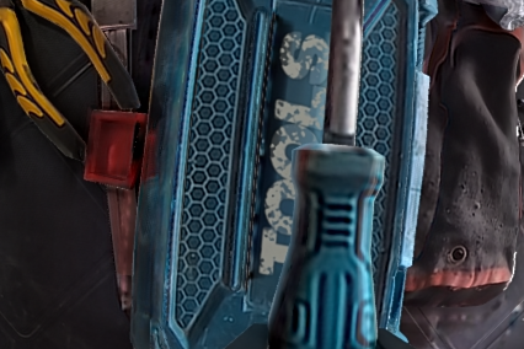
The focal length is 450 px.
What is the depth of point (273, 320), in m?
0.099
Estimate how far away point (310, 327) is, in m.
0.093
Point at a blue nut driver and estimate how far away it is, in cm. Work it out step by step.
Position in the image: (337, 196)
Opposite edges: (291, 163), (383, 168)
Apparent span = sqrt((383 - 291)^2 + (168 - 163)^2) = 92 px
Actual span: about 1.9 cm
Depth = focal length * actual span / apparent span = 450 * 1.9 / 92 = 9.3 cm
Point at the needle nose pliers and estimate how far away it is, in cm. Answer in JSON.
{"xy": [6, 31], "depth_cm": 20.0}
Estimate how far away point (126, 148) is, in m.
0.223
